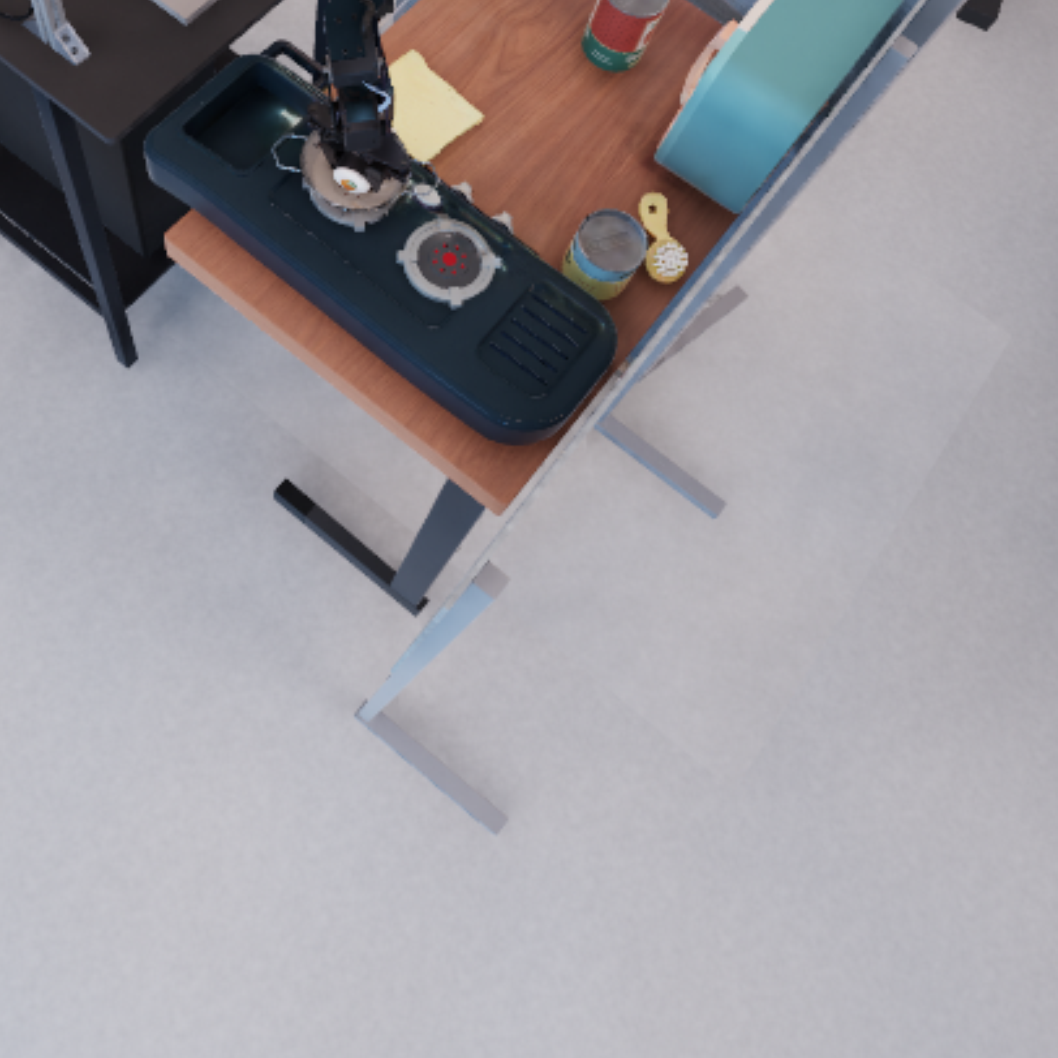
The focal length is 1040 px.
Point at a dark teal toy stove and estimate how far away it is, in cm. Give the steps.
Position in the image: (457, 300)
Endpoints: (196, 91), (586, 397)
Size in the image = √((586 − 196)² + (397 − 91)²) = 496 px
True size ≈ 45.0 cm
Depth = focal length × true size ÷ size in the image = 1040 × 45.0 ÷ 496 = 94.4 cm
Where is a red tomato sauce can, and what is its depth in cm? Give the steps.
Position in the image: (611, 35)
Endpoints: (594, 6), (653, 29)
Size in the image = √((653 − 594)² + (29 − 6)²) = 63 px
True size ≈ 6.4 cm
Depth = focal length × true size ÷ size in the image = 1040 × 6.4 ÷ 63 = 105.7 cm
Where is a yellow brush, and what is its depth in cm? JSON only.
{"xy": [663, 259], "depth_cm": 97.9}
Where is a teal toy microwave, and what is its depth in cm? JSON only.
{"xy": [806, 61], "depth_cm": 91.6}
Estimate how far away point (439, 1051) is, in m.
1.375
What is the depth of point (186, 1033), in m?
1.348
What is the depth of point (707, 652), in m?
1.612
